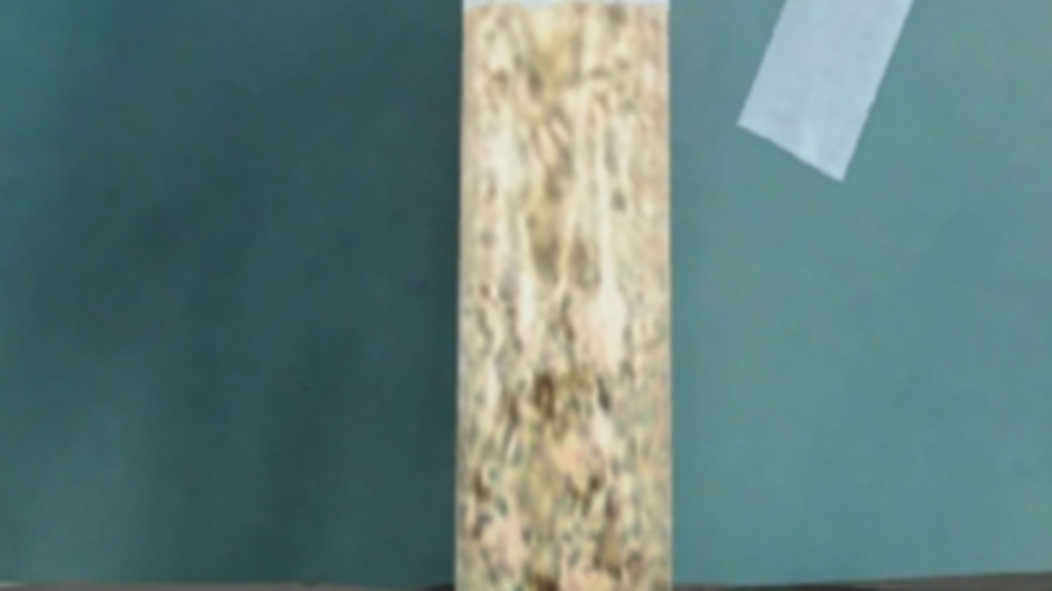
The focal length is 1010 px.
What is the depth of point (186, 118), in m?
0.146
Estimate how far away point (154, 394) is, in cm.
14.3
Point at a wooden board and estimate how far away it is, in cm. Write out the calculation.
Pixel: (563, 443)
Endpoints: (460, 244), (668, 244)
Size in the image = 668 − 460 = 208 px
Real size ≈ 1.5 cm
Depth = focal length × real size / size in the image = 1010 × 1.5 / 208 = 7.3 cm
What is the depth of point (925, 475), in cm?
14.3
